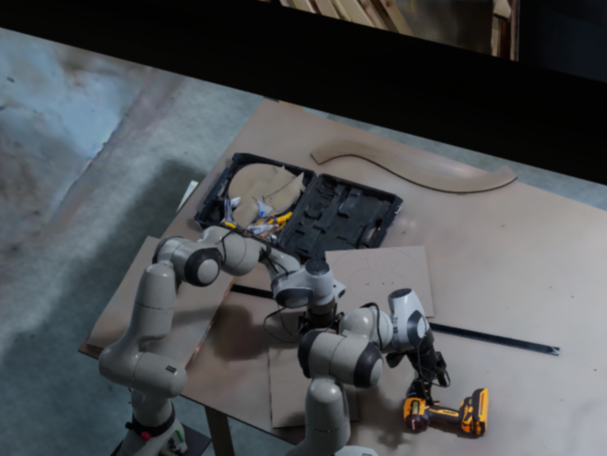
Can you measure the long black strip at pixel (550, 351) to the flat rounded cutout at pixel (247, 216)? Use feet. Roughly is fine.
Answer: 4 ft
The long black strip at pixel (550, 351) is how far from the camera? Use feet. Roughly is fine.
Answer: 14 ft
Given 10 ft, is the long curved strip at pixel (386, 160) nearer the camera than that? True or false?
Answer: False
i need the depth for the flat rounded cutout at pixel (247, 216)
Use feet. Roughly is fine.
Answer: 16 ft
Let me know the depth of the cordless drill at pixel (470, 420). Use feet. Roughly is fine.
Answer: 14 ft
